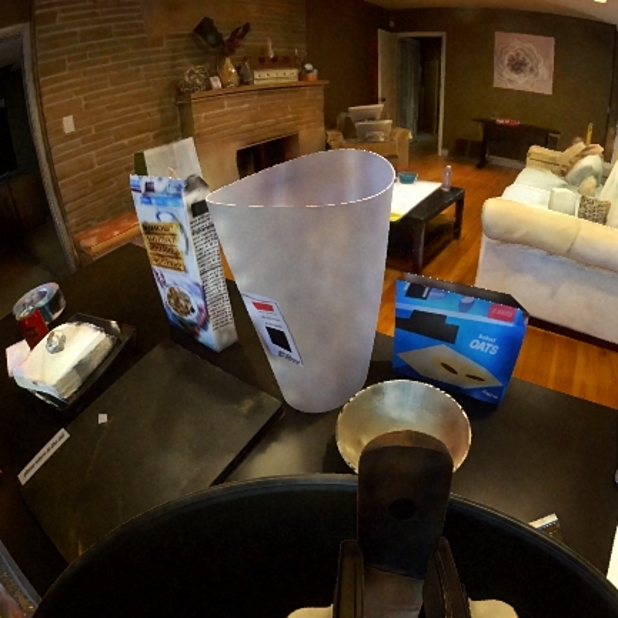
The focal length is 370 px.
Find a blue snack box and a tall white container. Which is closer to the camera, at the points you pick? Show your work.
Blue snack box: pixel (430, 327), depth ~ 51.1 cm
Tall white container: pixel (296, 213), depth ~ 30.6 cm
Depths: 30.6 < 51.1
Answer: tall white container
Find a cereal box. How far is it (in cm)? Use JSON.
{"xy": [184, 247], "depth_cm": 51.8}
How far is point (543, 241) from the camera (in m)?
1.574
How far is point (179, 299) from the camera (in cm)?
61.6
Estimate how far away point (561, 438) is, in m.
0.457
